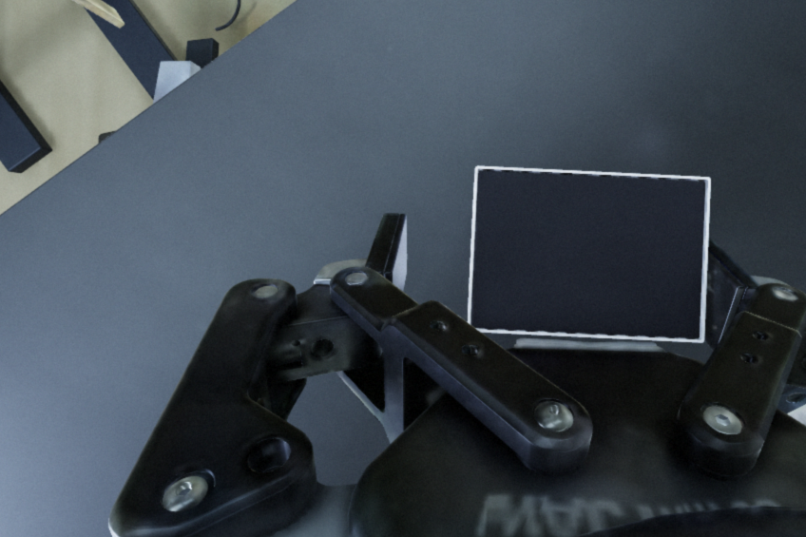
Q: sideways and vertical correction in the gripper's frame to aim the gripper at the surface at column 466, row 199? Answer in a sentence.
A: The in-plane displacement from the gripper axis to the surface at column 466, row 199 amounts to 0.9 inches to the left and 1.3 inches down.
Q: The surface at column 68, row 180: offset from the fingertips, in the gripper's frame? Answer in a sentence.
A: The fingertips will meet the surface at column 68, row 180 after a gripper-frame move of 9.7 inches to the left, 0.9 inches down and 4.7 inches forward.
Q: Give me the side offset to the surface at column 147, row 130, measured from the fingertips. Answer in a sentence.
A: The left/right displacement of the surface at column 147, row 130 relative to the tool tip is 8.0 inches to the left.
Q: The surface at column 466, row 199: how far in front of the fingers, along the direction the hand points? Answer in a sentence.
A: Ignoring sideways offset, the surface at column 466, row 199 is ahead of the fingertips along the gripper's axis by 4.5 inches.
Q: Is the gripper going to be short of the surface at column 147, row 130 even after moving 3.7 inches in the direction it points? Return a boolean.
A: True
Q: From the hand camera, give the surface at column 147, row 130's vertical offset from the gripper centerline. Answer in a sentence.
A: The vertical component of the surface at column 147, row 130's offset from the gripper axis, in the wrist image, is 0.1 inches up.
